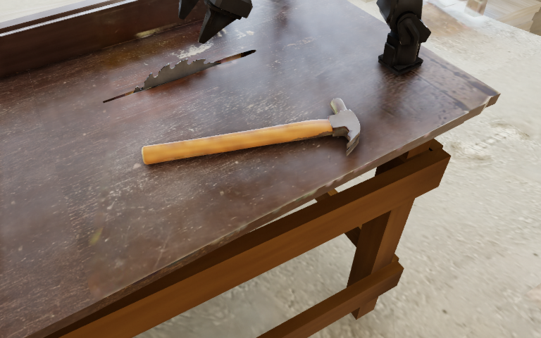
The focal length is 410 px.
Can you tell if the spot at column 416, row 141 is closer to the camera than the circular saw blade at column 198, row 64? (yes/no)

Yes

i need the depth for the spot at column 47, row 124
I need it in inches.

29.9

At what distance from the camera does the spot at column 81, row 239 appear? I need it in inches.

22.8

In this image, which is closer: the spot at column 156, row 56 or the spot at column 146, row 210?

spot at column 146, row 210

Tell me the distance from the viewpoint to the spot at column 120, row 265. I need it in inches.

21.5

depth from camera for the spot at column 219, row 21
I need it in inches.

25.2

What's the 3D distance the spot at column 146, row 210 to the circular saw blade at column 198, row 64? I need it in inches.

14.5

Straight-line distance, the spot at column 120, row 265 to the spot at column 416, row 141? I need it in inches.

19.7

